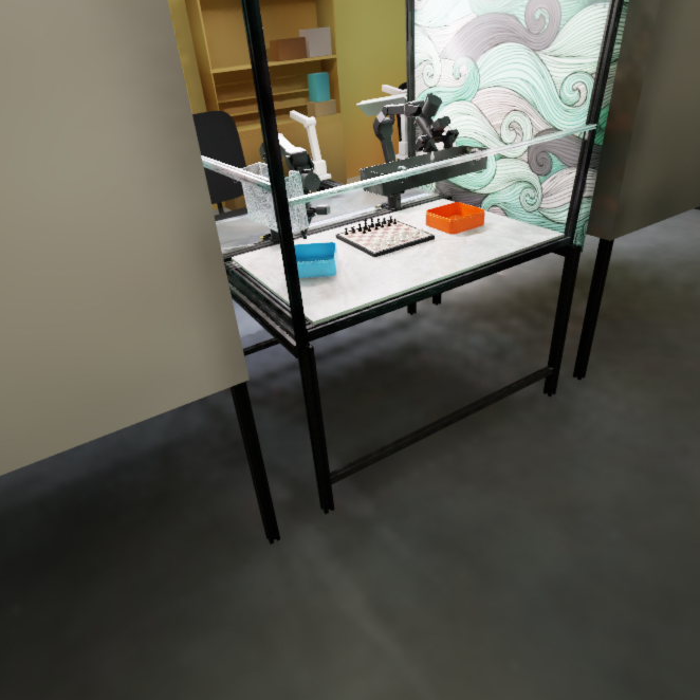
<question>Depth check: is pixel (575,669) in front of the orange bin @ (455,213) from the camera's point of view? Write 1 for yes and 0 for no.</question>
<answer>1</answer>
<question>Which is further off, pixel (118,223) or pixel (476,545)? Tell me briefly.</question>
<answer>Pixel (476,545).</answer>
<question>At what distance from the camera does pixel (481,229) appear? Answer in a sentence.</question>
<answer>The camera is 2.12m from pixel (481,229).</answer>
<question>What's the range from the camera to pixel (591,474)? Answer in a sentence.</question>
<answer>That's 1.97m.</answer>
<question>Estimate depth: pixel (399,346). Answer in a sentence.</question>
<answer>The depth is 2.86m.</answer>
